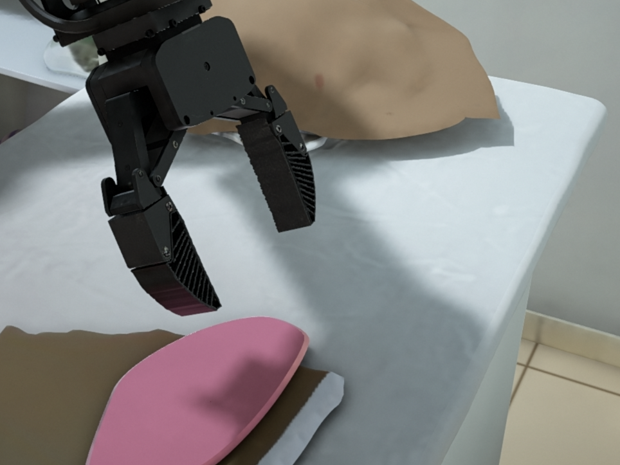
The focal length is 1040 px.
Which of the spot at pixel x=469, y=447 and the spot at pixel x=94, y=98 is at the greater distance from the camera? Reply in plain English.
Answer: Comparing how far the spot at pixel x=469, y=447 and the spot at pixel x=94, y=98 are from the camera, the farther is the spot at pixel x=469, y=447.
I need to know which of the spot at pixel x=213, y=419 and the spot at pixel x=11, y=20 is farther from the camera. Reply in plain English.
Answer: Comparing how far the spot at pixel x=213, y=419 and the spot at pixel x=11, y=20 are from the camera, the farther is the spot at pixel x=11, y=20.
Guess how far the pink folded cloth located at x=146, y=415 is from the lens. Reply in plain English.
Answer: The estimated depth of the pink folded cloth located at x=146, y=415 from the camera is 0.601m.
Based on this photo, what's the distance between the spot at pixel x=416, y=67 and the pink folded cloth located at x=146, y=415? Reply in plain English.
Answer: From the spot at pixel x=416, y=67 to the pink folded cloth located at x=146, y=415 it is 0.452m.
